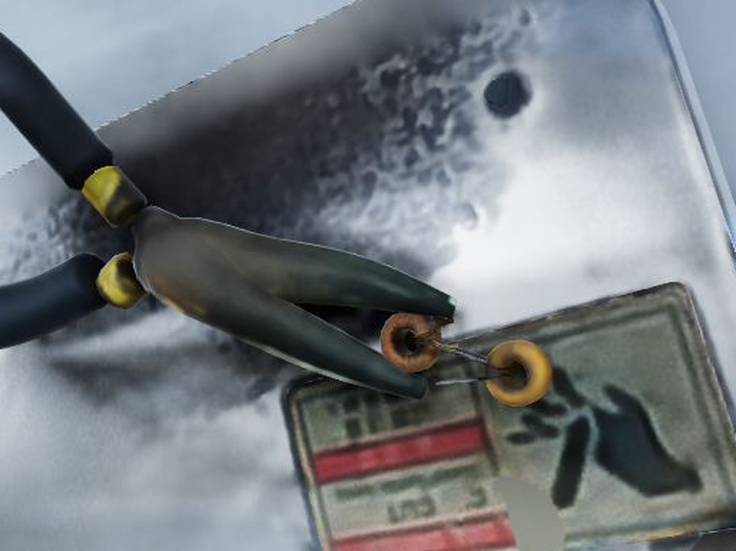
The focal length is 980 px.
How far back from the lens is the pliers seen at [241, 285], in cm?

16.0

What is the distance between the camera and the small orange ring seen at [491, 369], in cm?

15.1

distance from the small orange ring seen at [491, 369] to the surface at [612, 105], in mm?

43

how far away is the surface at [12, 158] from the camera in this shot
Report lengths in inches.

10.7

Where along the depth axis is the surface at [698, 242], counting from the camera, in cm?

14.1

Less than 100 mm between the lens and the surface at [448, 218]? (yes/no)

no

